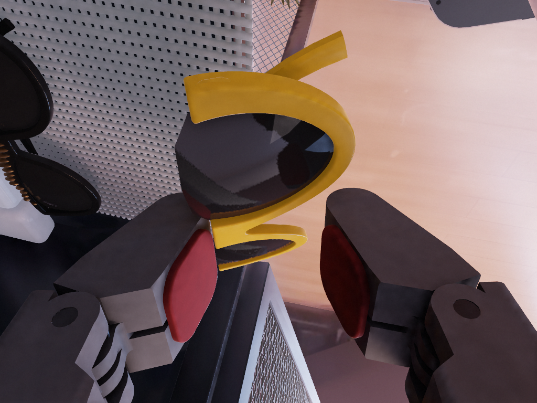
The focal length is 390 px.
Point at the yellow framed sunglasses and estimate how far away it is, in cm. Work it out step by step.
Pixel: (262, 138)
Edges: (180, 181), (353, 129)
Apparent span = √((353 − 180)² + (181 − 129)²) = 181 px
Actual span ≈ 4.3 cm
Distance = focal length × actual span / apparent span = 390 × 4.3 / 181 = 9.3 cm
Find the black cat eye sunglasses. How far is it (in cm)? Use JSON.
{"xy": [30, 119], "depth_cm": 19.0}
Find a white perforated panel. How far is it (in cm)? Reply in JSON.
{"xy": [236, 34], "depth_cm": 14.8}
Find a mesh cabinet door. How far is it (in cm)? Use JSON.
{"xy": [234, 373], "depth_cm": 23.6}
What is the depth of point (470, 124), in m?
1.66
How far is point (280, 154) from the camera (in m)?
0.09
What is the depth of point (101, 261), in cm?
11.2
